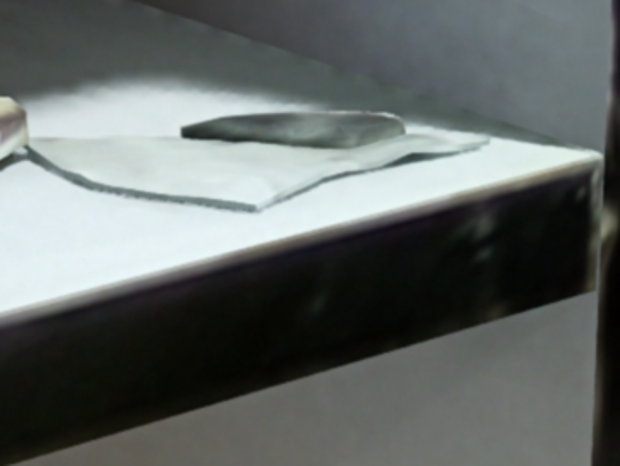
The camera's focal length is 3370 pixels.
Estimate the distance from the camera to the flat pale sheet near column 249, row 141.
Approx. 604 mm
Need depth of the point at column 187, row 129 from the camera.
Approx. 609 mm
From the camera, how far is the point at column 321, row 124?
Approx. 606 mm
